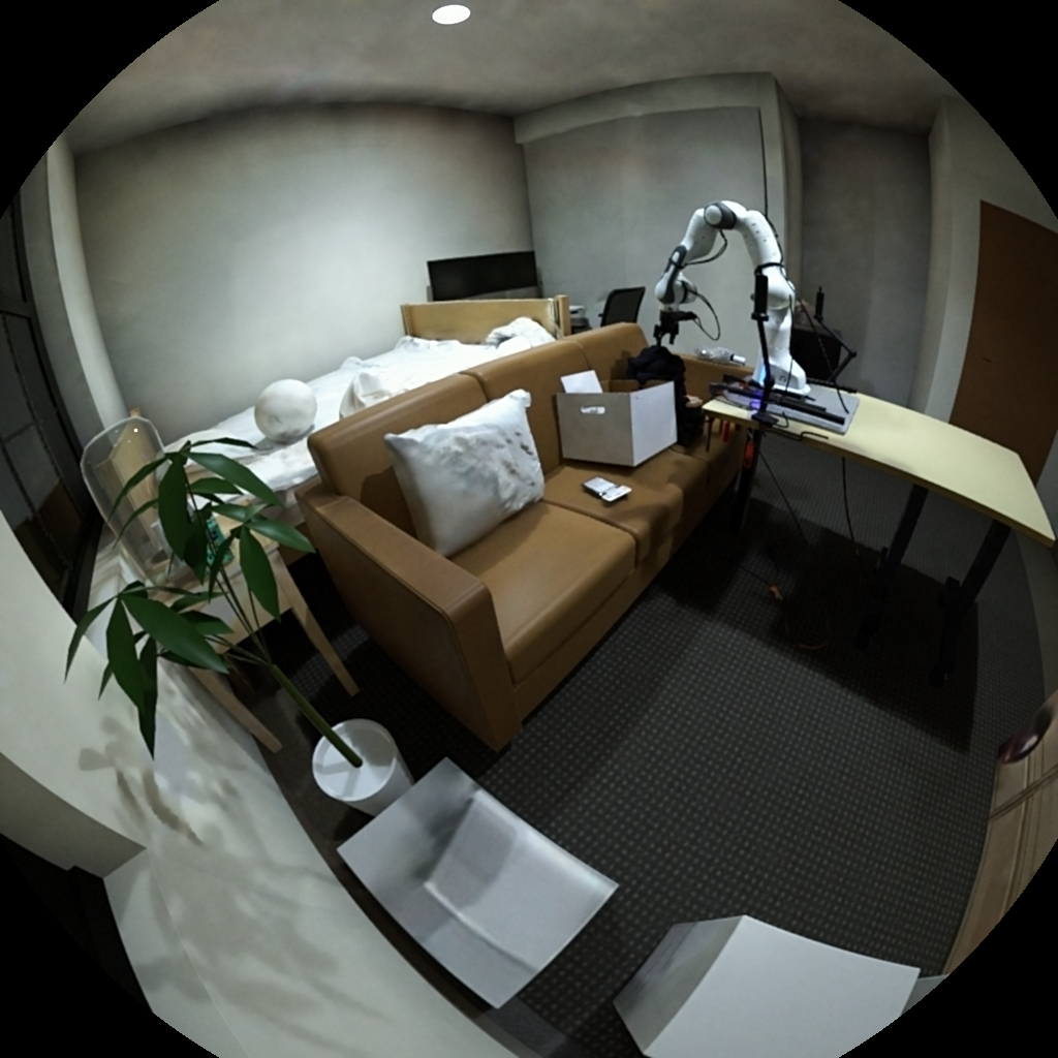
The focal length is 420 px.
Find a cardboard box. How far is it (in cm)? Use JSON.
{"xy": [618, 430], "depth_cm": 141.9}
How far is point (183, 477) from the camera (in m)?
0.278
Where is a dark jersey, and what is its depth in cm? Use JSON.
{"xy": [646, 370], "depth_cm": 167.6}
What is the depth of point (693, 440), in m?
1.673
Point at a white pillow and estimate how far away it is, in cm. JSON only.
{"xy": [465, 493], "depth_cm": 111.7}
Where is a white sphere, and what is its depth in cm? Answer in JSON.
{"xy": [298, 401], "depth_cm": 154.3}
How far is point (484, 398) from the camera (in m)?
1.384
